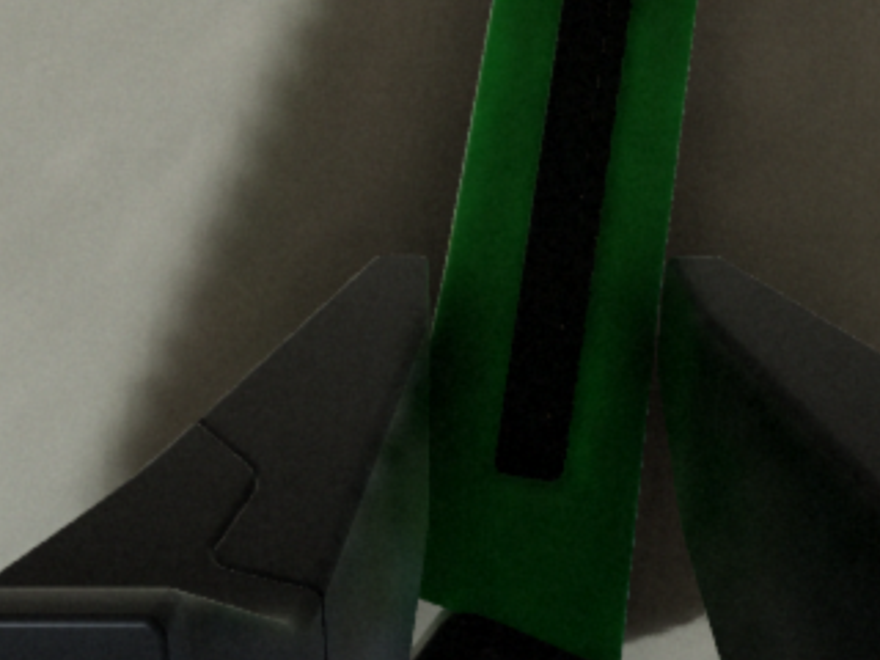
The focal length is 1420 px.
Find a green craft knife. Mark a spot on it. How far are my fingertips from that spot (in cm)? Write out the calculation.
Where the fingertips would meet: pixel (522, 318), depth ≈ 11.4 cm
Green craft knife: pixel (559, 160), depth ≈ 11.6 cm
Forward = object depth - fingertip depth = 11.6 - 11.4 = 0.2 cm
Right of the fingertips ≈ 0.3 cm
Down from the fingertips ≈ -1.3 cm
Distance = √(forward² + right² + down²) = √(0.2² + 0.3² + (-1.3)²) = 1.3 cm
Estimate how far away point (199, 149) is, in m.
0.149
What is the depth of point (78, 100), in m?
0.150
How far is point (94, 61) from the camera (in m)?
0.151
